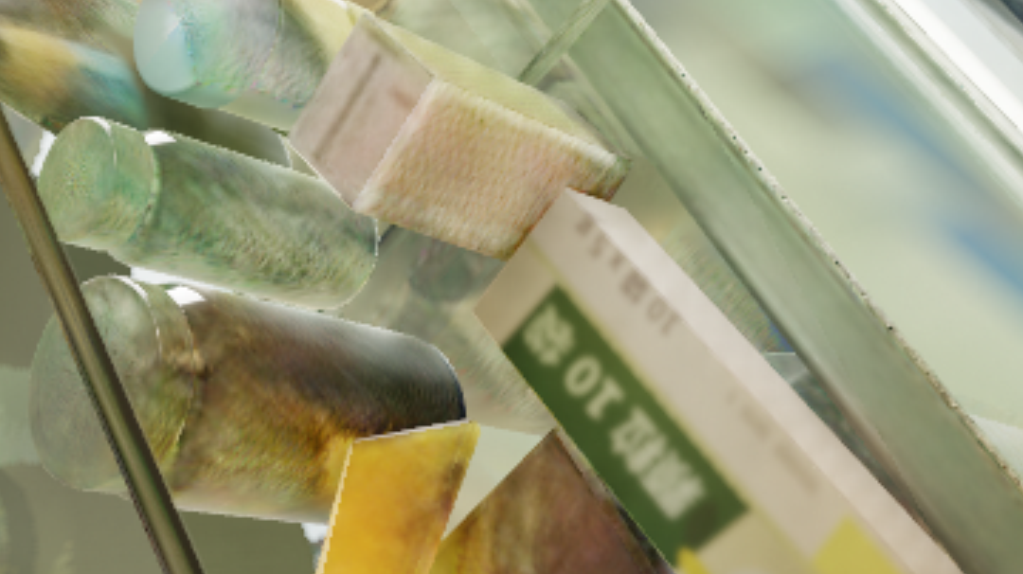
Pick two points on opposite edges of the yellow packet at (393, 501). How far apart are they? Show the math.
Actual size ≈ 3.0 cm
Edge pixels: (338, 487), (448, 516)
Size in pixels = √((448 - 338)² + (516 - 487)²) = 114 px
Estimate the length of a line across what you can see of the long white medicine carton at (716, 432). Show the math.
Actual size ≈ 5.1 cm
Edge pixels: (629, 514), (779, 375)
Size in pixels = √((779 - 629)² + (514 - 375)²) = 205 px
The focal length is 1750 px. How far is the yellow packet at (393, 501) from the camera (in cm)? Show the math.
Depth = focal length × actual size / size in pixels = 1750 × 3.0 / 114 = 46.1 cm
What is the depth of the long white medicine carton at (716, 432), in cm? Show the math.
Depth = focal length × actual size / size in pixels = 1750 × 5.1 / 205 = 43.5 cm
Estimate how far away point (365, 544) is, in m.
0.45
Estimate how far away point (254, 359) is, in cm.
44.5
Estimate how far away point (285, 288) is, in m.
0.53
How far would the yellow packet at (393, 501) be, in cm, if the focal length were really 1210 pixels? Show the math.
Depth = focal length × actual size / size in pixels = 1210 × 3.0 / 114 = 31.8 cm
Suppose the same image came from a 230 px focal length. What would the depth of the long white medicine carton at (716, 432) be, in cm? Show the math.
Depth = focal length × actual size / size in pixels = 230 × 5.1 / 205 = 5.7 cm
